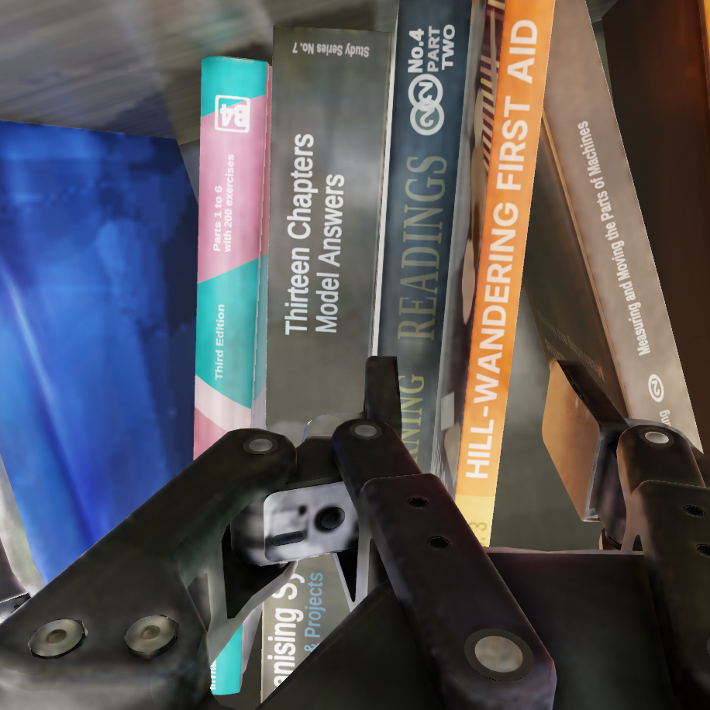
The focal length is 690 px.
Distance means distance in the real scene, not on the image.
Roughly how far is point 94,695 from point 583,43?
22.4 centimetres

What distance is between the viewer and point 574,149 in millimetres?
228

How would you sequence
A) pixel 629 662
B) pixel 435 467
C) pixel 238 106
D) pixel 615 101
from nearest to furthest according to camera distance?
pixel 629 662 < pixel 238 106 < pixel 435 467 < pixel 615 101

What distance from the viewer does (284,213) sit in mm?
207

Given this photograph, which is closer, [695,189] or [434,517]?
[434,517]

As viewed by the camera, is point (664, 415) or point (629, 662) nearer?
point (629, 662)

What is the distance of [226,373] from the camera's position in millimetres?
235

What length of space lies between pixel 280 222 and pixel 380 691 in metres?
0.157

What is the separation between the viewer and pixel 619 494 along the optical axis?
126 millimetres

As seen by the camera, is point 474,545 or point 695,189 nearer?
point 474,545

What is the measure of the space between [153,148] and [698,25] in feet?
0.767

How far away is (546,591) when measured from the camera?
8.8 centimetres

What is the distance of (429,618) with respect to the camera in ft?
0.243

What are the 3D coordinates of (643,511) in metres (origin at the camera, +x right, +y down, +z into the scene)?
(0.041, 0.022, 0.097)

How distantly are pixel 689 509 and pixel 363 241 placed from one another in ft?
0.440

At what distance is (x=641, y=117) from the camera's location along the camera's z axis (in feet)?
0.979

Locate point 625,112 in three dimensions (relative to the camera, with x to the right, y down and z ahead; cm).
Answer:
(12.8, -11.5, 32.7)

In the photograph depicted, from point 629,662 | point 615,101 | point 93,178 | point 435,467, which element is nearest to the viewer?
point 629,662

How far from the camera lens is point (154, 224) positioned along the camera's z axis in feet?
1.016

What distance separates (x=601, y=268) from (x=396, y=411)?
134 millimetres

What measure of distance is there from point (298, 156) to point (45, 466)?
4.47 inches

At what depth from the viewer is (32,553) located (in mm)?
180

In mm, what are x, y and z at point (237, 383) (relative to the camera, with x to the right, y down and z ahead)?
(-40, 10, 236)
